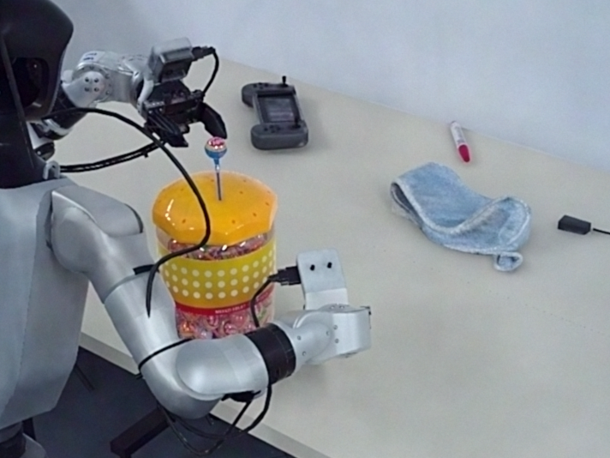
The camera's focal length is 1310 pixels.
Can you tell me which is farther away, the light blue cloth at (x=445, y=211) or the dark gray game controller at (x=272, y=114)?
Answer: dark gray game controller
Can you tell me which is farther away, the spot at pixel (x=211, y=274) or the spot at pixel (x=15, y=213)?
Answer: spot at pixel (x=211, y=274)
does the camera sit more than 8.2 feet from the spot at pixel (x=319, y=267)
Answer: no
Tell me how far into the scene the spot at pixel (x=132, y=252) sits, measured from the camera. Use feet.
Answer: 4.3
